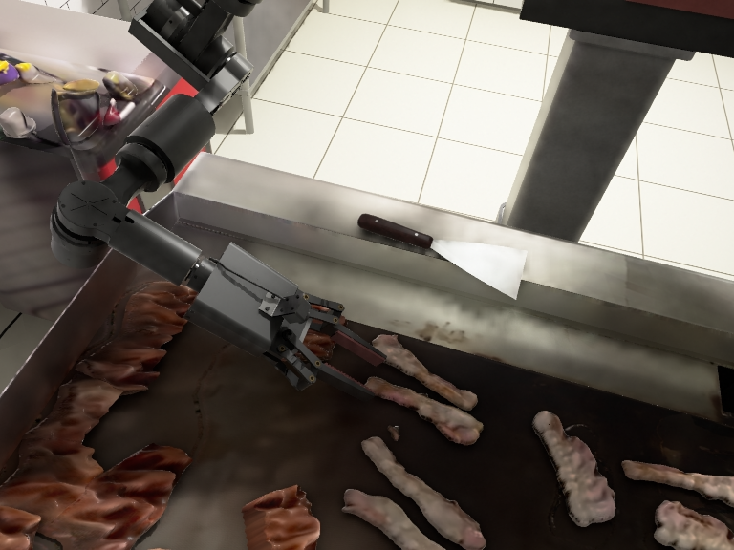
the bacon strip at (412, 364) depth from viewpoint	72 centimetres
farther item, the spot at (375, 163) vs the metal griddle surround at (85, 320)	the spot at (375, 163)
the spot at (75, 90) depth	115 centimetres
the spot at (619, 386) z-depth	74 centimetres
